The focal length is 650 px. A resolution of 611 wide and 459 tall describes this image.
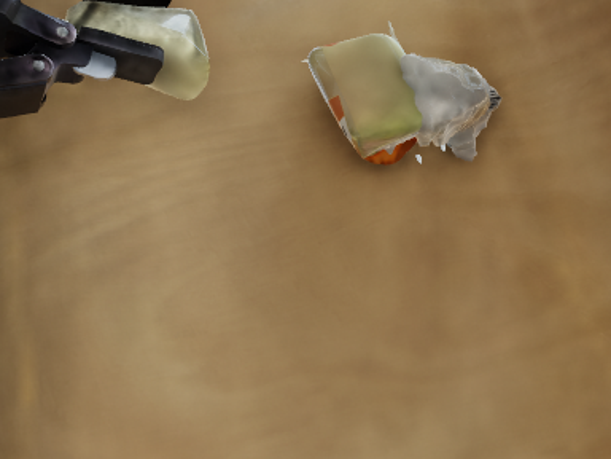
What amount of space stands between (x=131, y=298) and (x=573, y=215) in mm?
233

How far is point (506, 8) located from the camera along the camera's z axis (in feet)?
1.265

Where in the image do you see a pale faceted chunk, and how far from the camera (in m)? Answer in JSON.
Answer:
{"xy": [183, 56], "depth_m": 0.276}

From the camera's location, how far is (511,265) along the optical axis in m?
0.349

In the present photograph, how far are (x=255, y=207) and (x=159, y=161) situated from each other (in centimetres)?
5.4

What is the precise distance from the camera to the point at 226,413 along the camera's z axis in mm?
294

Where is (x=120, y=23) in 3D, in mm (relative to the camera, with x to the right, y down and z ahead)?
(-80, -89, 268)

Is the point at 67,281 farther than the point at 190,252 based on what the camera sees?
No

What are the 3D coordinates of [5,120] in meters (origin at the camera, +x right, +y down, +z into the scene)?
(-0.148, -0.053, 0.304)

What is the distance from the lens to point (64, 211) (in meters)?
0.298

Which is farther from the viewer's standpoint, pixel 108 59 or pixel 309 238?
pixel 309 238

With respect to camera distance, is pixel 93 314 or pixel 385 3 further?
pixel 385 3

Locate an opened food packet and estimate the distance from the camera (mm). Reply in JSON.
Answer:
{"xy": [424, 105], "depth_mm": 297}

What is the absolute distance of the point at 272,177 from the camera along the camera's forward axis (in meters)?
0.335

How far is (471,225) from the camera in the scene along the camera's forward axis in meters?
0.351

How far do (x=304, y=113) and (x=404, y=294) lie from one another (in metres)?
0.107

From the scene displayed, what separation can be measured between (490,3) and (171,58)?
21.2 cm

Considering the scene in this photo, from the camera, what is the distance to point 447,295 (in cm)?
33.4

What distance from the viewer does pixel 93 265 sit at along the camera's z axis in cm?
29.4
